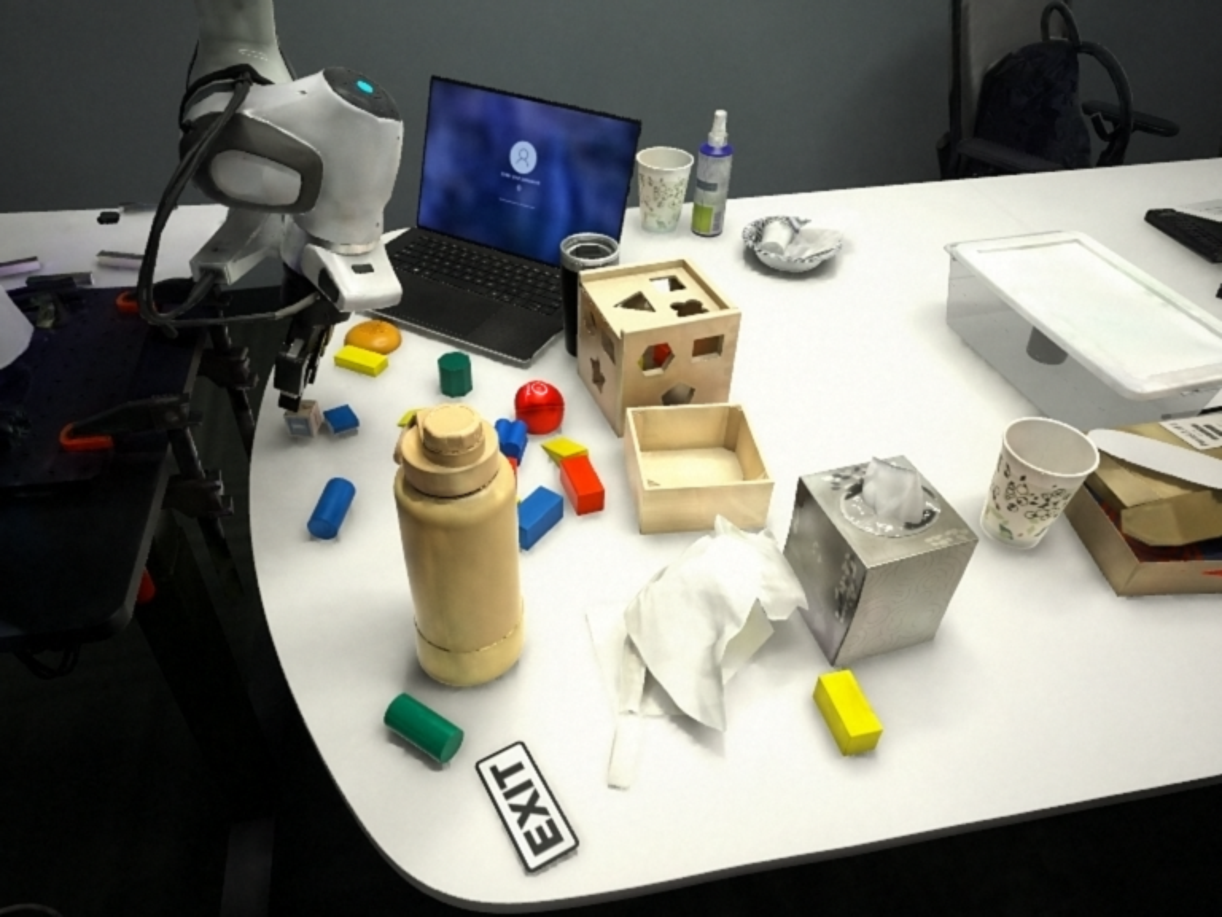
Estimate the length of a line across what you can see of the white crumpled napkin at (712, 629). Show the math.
Real size ≈ 19.3 cm
Endpoints: (611, 701), (793, 572)
Size in pixels = √((793 - 611)² + (701 - 572)²) = 223 px
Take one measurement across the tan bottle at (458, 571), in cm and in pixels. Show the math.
Real size ≈ 8.7 cm
Endpoints: (408, 577), (520, 565)
Size in pixels = √((520 - 408)² + (577 - 565)²) = 113 px
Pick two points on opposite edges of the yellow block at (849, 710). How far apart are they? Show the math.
Real size ≈ 3.9 cm
Endpoints: (825, 723), (867, 702)
Size in pixels = √((867 - 825)² + (723 - 702)²) = 47 px
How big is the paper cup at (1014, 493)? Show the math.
Real size ≈ 13.3 cm
Endpoints: (984, 532), (1069, 425)
Size in pixels = √((1069 - 984)² + (532 - 425)²) = 137 px
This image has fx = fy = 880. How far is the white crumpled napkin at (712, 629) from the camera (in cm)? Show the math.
Depth = focal length · real size / size in pixels = 880 · 19.3 / 223 = 76.2 cm
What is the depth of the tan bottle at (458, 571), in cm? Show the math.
Depth = focal length · real size / size in pixels = 880 · 8.7 / 113 = 67.8 cm
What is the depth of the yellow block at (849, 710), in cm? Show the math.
Depth = focal length · real size / size in pixels = 880 · 3.9 / 47 = 73.0 cm
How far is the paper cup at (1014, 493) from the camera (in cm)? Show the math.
Depth = focal length · real size / size in pixels = 880 · 13.3 / 137 = 85.4 cm
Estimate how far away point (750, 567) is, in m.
0.747
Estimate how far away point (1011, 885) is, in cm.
132.8
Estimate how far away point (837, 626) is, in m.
0.754
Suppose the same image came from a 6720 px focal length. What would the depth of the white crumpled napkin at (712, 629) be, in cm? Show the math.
Depth = focal length · real size / size in pixels = 6720 · 19.3 / 223 = 581.6 cm
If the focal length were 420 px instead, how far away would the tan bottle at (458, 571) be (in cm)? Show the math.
Depth = focal length · real size / size in pixels = 420 · 8.7 / 113 = 32.3 cm
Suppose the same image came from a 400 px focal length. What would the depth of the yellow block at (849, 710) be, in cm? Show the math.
Depth = focal length · real size / size in pixels = 400 · 3.9 / 47 = 33.2 cm
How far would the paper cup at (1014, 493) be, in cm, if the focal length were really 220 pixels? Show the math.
Depth = focal length · real size / size in pixels = 220 · 13.3 / 137 = 21.4 cm
